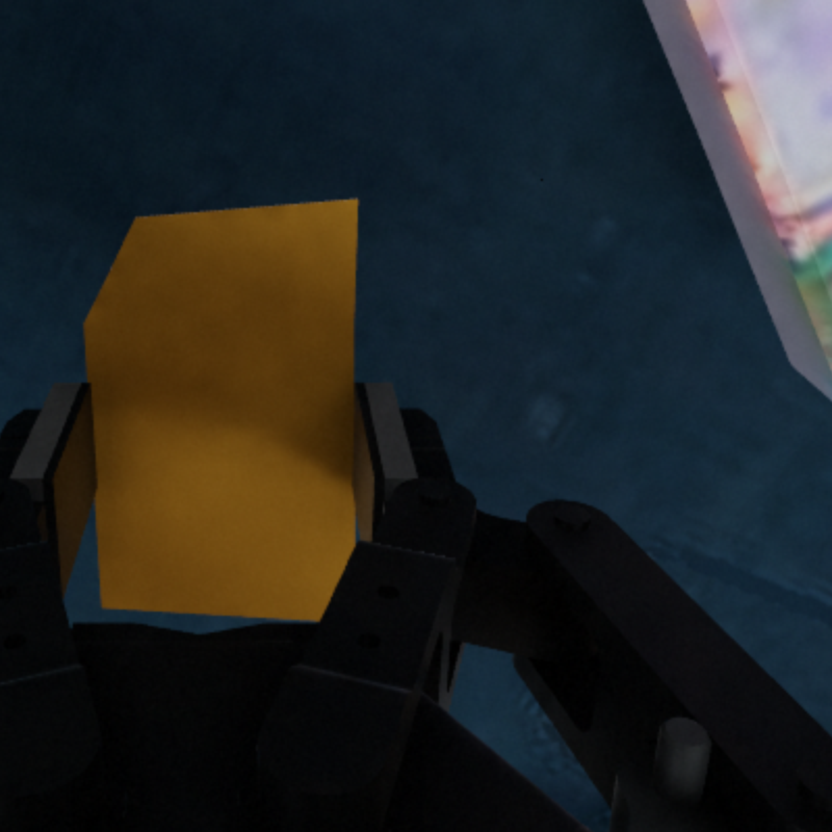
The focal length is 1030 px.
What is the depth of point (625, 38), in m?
0.309
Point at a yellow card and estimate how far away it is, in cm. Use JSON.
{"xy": [227, 302], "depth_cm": 18.2}
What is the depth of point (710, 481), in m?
0.361
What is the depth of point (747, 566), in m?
0.373
